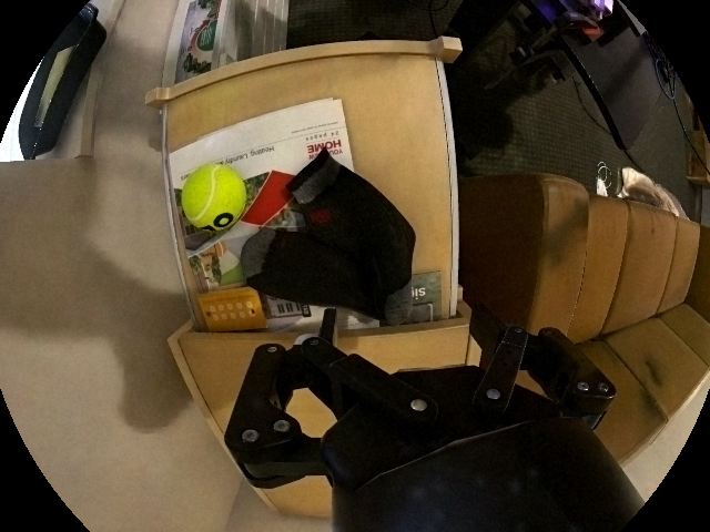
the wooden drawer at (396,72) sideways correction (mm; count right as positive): 11
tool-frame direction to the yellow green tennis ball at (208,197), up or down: up
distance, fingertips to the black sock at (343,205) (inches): 4.7
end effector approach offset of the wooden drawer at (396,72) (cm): 11.5
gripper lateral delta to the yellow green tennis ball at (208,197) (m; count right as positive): -0.160
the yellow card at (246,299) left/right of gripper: left
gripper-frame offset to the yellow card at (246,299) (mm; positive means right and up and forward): -159, -39, 104
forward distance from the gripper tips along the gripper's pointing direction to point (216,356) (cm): 7.8
